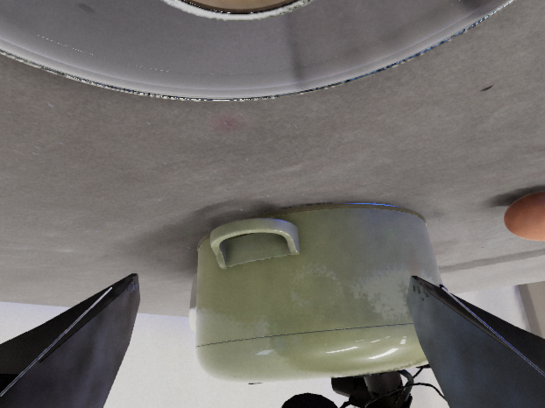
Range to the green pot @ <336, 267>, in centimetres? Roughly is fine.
roughly 33 cm

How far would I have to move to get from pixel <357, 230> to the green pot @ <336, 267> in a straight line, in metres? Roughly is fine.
roughly 0.04 m

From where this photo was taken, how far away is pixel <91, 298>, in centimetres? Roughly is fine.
roughly 12 cm

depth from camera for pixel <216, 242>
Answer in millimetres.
roughly 339 mm

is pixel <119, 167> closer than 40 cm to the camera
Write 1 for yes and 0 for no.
1

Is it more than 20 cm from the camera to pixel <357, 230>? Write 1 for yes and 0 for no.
1

